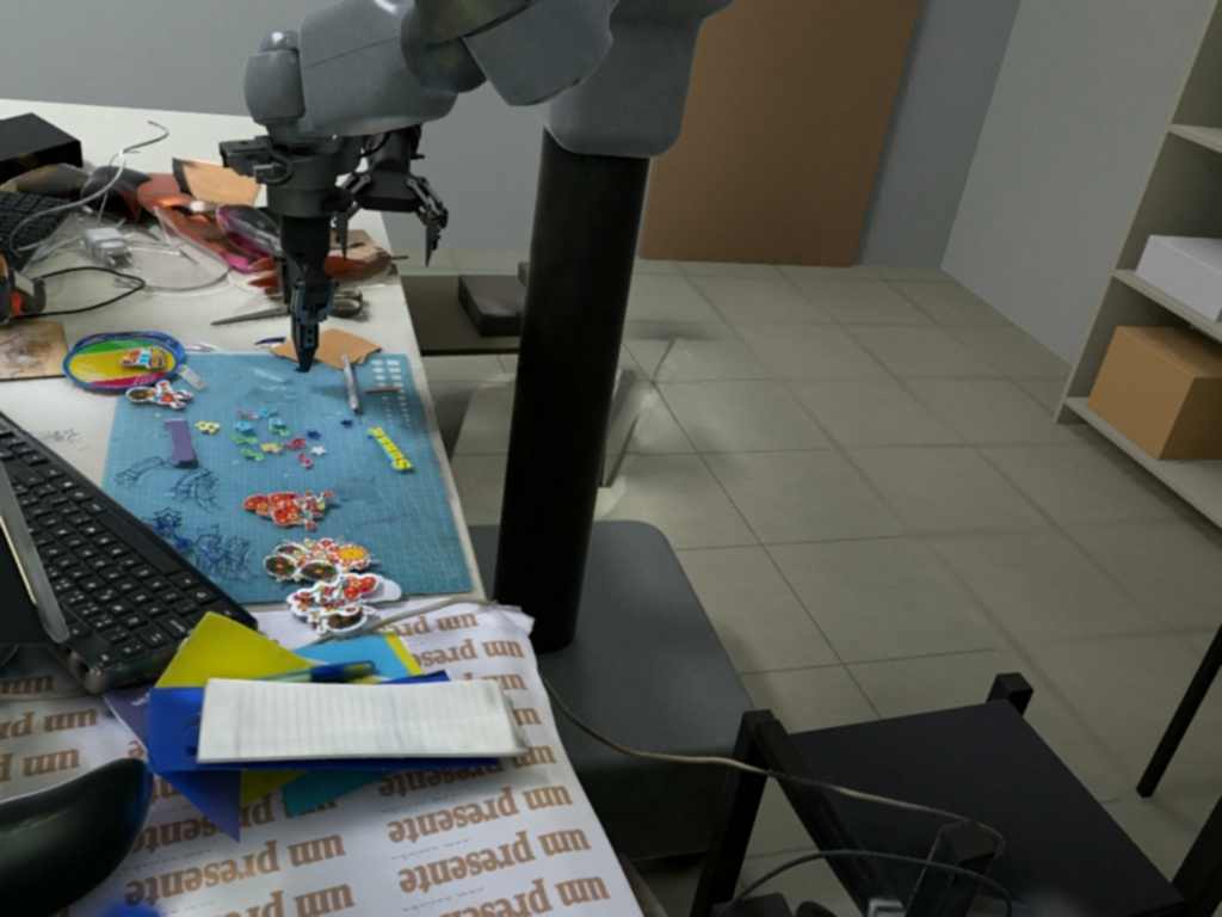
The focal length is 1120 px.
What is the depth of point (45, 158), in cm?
161.3
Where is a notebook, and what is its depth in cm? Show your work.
Location: (462, 725)
Opposite edges: (201, 720), (515, 720)
Span in the image = 515 - 201 = 314 px
Real span ≈ 20.7 cm
Depth = focal length × real span / span in the image = 1120 × 20.7 / 314 = 73.8 cm
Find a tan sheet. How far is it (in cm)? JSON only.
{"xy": [351, 345], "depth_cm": 128.5}
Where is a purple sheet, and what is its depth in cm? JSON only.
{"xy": [210, 795], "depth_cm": 67.8}
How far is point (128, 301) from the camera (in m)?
1.318
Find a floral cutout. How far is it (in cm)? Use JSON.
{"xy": [347, 552], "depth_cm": 94.2}
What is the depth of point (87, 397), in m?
1.116
